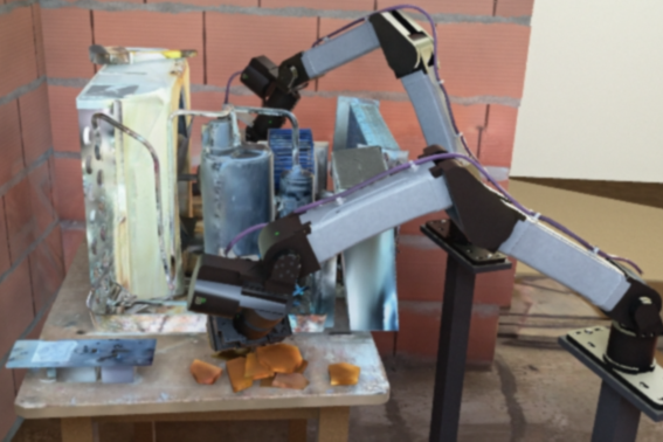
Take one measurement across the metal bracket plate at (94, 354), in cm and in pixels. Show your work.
Real span ~ 19.3 cm
Edge pixels: (8, 361), (153, 361)
Span in pixels = 153 - 8 = 145 px
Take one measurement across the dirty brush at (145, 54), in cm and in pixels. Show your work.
Real span ~ 19.0 cm
Edge pixels: (88, 54), (197, 54)
Span in pixels = 197 - 88 = 109 px
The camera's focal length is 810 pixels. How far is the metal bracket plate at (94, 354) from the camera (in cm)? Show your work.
Distance from the camera = focal length * real span / span in pixels = 810 * 19.3 / 145 = 107.8 cm
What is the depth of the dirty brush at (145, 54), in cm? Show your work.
Distance from the camera = focal length * real span / span in pixels = 810 * 19.0 / 109 = 141.2 cm
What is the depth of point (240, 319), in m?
1.06
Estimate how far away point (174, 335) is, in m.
1.23
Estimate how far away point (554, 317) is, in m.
2.71
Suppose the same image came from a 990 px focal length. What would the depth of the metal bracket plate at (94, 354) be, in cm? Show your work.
Distance from the camera = focal length * real span / span in pixels = 990 * 19.3 / 145 = 131.8 cm
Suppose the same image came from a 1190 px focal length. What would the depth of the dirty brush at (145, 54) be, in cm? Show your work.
Distance from the camera = focal length * real span / span in pixels = 1190 * 19.0 / 109 = 207.4 cm
